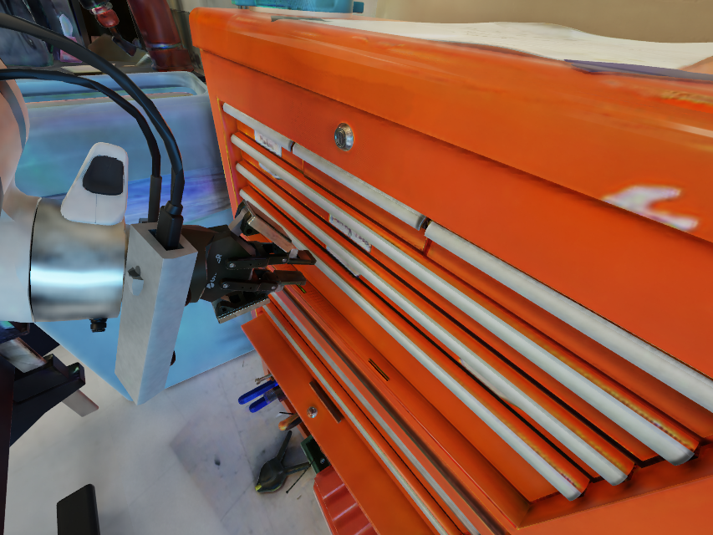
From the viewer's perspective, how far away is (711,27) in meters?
0.293

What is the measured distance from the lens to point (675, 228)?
0.124 m

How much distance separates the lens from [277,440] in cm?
87.3

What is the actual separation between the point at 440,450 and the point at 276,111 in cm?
39.2

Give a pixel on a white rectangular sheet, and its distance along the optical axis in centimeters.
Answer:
[623,56], 16.9 centimeters

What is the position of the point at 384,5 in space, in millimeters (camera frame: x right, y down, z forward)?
(42, -441, 495)

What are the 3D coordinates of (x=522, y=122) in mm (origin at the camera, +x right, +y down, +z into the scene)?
(75, -67, 141)

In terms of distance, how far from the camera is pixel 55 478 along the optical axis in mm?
721

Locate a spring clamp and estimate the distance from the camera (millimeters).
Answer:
(268, 473), 782 millimeters

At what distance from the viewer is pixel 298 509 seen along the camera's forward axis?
76.4 centimetres

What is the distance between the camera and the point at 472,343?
248 mm

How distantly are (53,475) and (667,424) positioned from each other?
1.242 m

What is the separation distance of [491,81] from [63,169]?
1.991 ft

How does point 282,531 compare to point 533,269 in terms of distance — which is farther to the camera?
point 282,531

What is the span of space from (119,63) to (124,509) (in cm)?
168.9

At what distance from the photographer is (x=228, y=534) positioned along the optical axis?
705 mm

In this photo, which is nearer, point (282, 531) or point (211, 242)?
point (211, 242)

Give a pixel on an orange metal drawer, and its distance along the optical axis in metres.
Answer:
(547, 364), 0.196 metres

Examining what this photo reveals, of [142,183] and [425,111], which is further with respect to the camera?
[142,183]

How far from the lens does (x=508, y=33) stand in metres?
0.303
